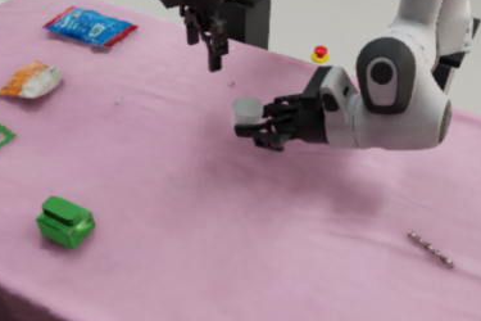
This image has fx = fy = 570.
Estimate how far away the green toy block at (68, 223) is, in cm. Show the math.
Real span ≈ 7.5 cm
Edge pixels: (42, 210), (88, 233)
Span in the image = √((88 - 42)² + (233 - 210)²) = 51 px
Depth = focal length · real span / span in the image = 570 · 7.5 / 51 = 83.8 cm
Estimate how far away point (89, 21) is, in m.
1.278
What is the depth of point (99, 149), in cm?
101.7
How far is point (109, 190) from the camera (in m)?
0.946
